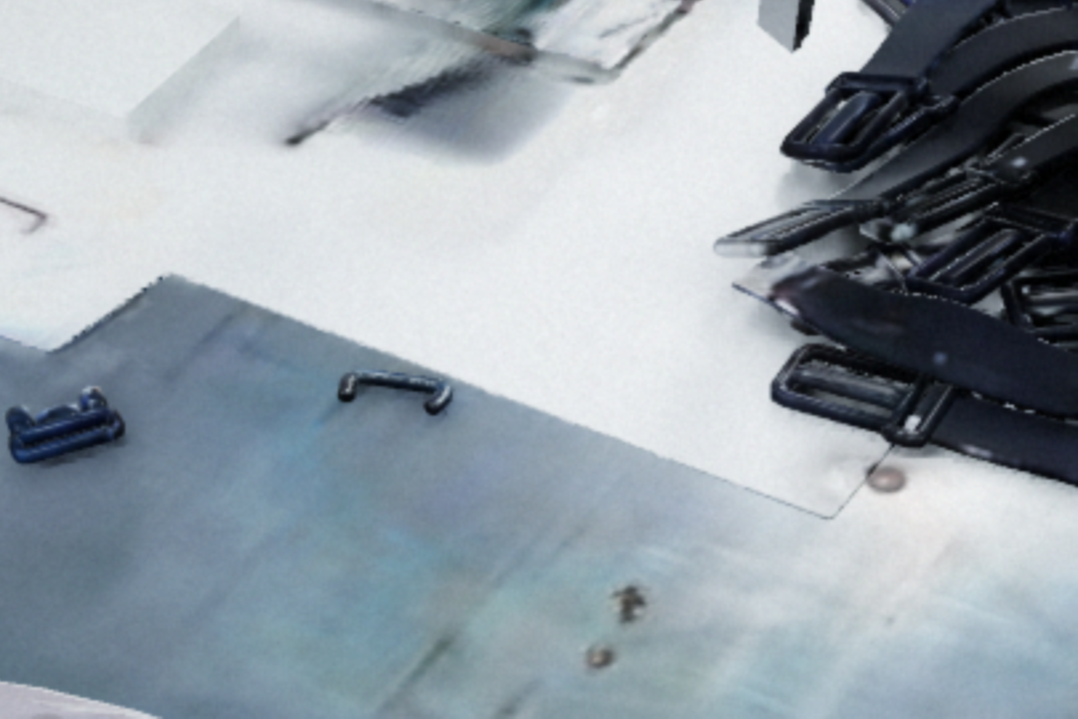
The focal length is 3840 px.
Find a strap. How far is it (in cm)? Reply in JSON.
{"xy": [980, 342], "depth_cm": 93.2}
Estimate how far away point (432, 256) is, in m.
1.000
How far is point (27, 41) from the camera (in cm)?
107.5
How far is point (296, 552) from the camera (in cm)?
91.6
